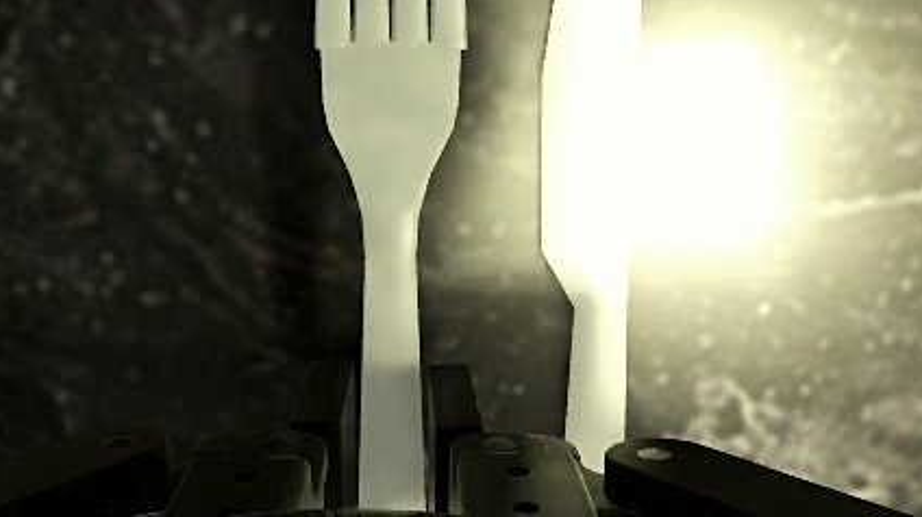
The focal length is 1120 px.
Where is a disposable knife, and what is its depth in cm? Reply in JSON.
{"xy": [605, 22], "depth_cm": 18.7}
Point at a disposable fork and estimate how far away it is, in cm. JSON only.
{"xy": [412, 120], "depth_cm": 17.5}
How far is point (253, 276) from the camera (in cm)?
19.4
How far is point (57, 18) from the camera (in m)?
0.188
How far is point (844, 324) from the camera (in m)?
0.197
